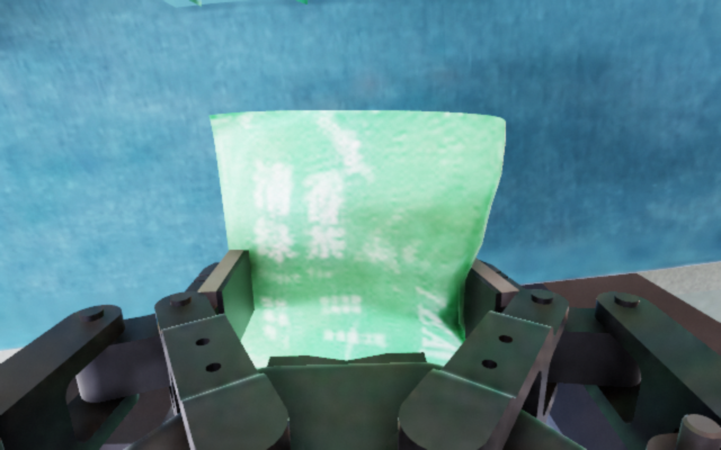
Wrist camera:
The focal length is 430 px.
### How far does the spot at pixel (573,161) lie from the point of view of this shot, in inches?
Estimated at 8.9 inches.

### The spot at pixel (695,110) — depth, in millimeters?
The spot at pixel (695,110) sits about 221 millimeters away.

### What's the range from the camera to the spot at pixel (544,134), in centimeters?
22.1 centimeters from the camera.

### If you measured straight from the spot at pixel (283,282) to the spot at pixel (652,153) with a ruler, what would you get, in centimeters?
About 20.6 centimeters apart.

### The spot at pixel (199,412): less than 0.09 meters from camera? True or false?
True

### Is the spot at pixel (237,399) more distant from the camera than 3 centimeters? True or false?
True

